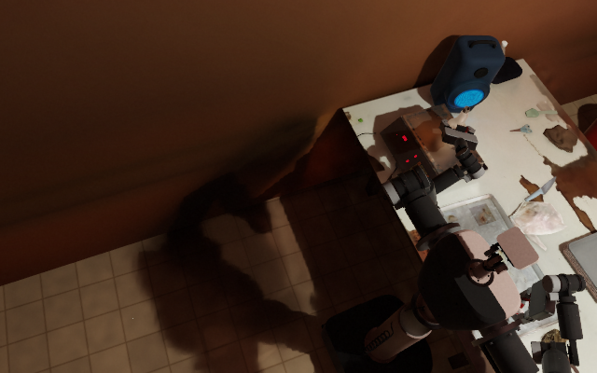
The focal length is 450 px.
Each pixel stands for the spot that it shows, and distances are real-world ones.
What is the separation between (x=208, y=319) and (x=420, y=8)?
2.039 m

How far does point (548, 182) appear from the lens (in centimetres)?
230.6

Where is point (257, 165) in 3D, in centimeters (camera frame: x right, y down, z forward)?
(-24.1, -12.4, 264.5)

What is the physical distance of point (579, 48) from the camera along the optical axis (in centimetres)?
302.8

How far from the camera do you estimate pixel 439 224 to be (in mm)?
1509

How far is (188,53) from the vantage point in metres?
1.725

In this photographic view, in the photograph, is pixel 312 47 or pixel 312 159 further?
pixel 312 159

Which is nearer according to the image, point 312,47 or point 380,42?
point 312,47

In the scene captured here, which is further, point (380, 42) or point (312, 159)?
point (312, 159)

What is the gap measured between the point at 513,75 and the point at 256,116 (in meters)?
1.545

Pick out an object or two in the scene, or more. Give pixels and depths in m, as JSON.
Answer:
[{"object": "dark blue speaker", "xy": [478, 62], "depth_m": 2.142}, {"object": "brown cloth", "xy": [559, 139], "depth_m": 2.423}]

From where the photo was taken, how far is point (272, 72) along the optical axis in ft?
6.580

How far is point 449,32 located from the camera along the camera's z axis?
2.277 meters

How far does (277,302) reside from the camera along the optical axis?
9.021 feet

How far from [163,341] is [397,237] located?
5.332ft

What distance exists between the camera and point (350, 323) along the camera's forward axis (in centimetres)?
248.4

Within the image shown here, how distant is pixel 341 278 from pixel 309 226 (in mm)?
414

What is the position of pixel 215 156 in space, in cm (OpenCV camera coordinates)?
(-44.2, -16.2, 238.9)
